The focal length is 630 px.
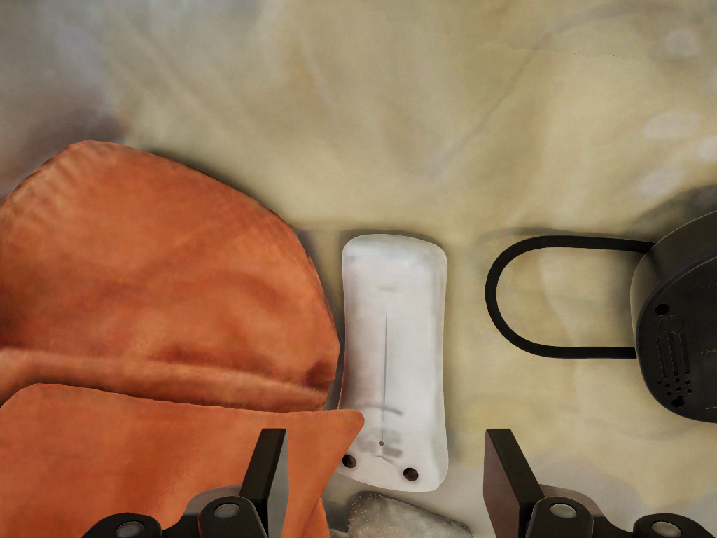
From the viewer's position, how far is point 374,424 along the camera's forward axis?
1.012 feet

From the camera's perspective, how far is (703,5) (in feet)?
0.649

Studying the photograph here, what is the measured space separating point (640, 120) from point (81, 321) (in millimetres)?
216

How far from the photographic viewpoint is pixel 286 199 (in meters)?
0.264

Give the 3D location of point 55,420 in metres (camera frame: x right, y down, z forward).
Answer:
(-0.104, 0.052, 0.218)

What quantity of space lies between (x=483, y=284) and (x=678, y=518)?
170mm

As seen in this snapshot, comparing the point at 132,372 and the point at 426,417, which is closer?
the point at 132,372

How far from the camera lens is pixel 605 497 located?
350 millimetres

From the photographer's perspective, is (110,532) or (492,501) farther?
(492,501)

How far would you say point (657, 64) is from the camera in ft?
0.721

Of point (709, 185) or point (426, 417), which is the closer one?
point (709, 185)

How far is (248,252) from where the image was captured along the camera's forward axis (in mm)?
256

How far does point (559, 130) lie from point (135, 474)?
202 mm

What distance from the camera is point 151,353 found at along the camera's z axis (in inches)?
9.41

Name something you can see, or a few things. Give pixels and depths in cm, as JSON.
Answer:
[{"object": "black cable", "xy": [582, 243], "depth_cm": 26.7}]

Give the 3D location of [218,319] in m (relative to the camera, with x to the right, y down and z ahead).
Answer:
(-0.055, 0.020, 0.250)

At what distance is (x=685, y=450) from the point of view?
12.57 inches

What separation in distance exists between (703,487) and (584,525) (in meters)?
0.255
